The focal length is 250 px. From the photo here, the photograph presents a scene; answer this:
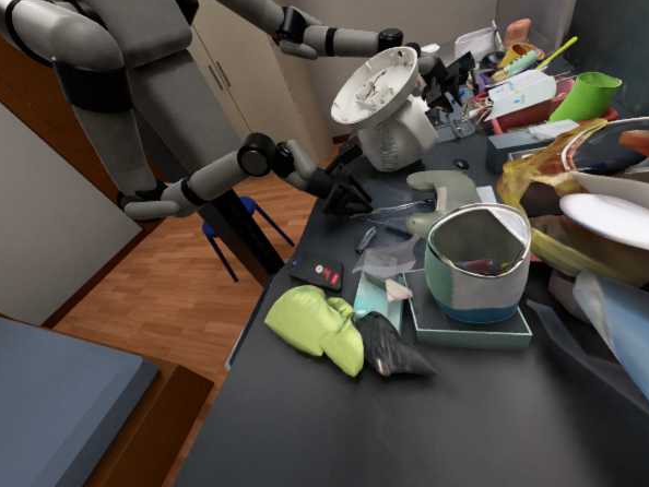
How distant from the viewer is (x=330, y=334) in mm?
343

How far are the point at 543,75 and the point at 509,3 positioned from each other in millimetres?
1360

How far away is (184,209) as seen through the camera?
526 mm

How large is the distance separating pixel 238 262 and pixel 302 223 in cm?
55.4

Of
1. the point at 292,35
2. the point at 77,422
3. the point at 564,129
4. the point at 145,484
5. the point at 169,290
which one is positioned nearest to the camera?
the point at 564,129

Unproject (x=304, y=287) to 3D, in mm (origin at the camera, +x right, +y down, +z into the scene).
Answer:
(-35, 76, 429)

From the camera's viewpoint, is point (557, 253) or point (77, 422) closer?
point (557, 253)

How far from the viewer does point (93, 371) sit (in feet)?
3.199

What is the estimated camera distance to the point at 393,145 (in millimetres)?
535

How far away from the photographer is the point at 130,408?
3.059 feet

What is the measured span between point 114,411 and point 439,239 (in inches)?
47.55

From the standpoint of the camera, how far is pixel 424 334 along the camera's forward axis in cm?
30.7

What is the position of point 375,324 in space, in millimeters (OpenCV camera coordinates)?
(68, 110, 336)

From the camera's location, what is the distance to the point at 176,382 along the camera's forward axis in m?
1.058

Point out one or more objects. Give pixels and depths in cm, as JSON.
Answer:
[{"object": "black pouch", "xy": [379, 333], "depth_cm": 32.5}, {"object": "green plastic cup", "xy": [598, 98], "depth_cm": 42.6}, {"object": "yellow-green cloth", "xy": [297, 316], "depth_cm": 38.5}, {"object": "black rounded slab", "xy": [299, 271], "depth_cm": 48.2}]

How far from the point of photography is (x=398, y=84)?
1.673 feet

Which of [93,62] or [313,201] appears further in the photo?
[313,201]

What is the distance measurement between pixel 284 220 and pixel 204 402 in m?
1.298
